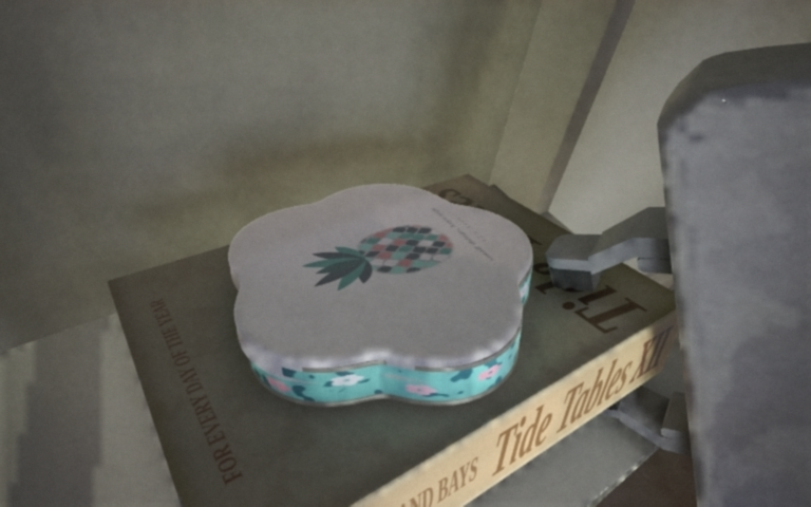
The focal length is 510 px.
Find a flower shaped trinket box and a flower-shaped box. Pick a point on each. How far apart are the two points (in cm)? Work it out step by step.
Flower shaped trinket box: pixel (356, 389), depth ~ 15.3 cm
Flower-shaped box: pixel (407, 295), depth ~ 17.0 cm
Offset in the image plane ~ 3.1 cm
Depth offset = 17.0 - 15.3 = 1.7 cm
Distance = sqrt(offset in the image plane**2 + depth offset**2) = sqrt(3.1**2 + 1.7**2) = 3.5 cm
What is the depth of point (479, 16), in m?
0.290
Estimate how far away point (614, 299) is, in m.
0.201
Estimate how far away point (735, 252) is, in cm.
14.5
